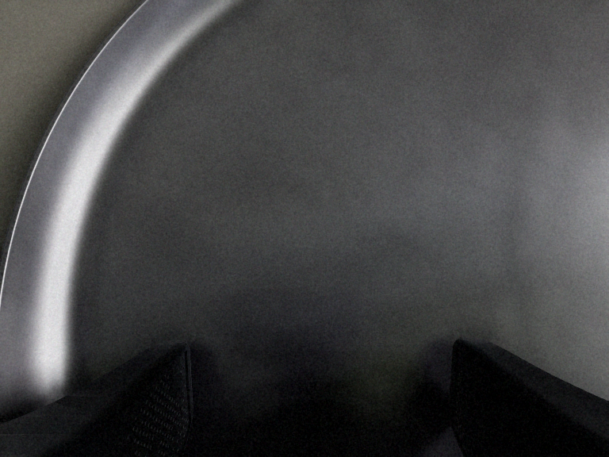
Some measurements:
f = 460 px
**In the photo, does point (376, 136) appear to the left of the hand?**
no

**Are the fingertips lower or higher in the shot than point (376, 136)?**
lower

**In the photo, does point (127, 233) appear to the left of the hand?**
yes

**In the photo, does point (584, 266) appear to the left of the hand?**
no

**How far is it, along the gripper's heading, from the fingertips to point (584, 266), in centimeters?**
1.9 cm

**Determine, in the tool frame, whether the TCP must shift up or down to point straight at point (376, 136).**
up

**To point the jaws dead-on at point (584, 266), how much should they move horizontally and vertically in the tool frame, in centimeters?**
7.2 cm to the right, 2.1 cm up

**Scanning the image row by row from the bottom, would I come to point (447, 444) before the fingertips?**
yes

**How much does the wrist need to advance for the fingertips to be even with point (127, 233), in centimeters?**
2.3 cm

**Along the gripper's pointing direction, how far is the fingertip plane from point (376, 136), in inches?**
1.5 in

